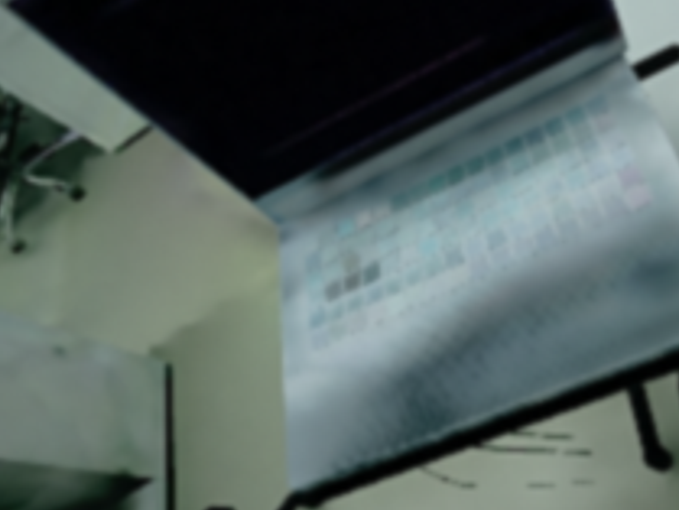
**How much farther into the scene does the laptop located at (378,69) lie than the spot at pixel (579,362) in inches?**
3.8

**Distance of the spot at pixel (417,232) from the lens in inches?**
18.4

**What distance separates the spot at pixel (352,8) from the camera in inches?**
15.8

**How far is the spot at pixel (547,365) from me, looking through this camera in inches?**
13.9

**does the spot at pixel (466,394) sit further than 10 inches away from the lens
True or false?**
true

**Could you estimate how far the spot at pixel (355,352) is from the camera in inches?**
18.0

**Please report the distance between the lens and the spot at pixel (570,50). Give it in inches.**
16.1

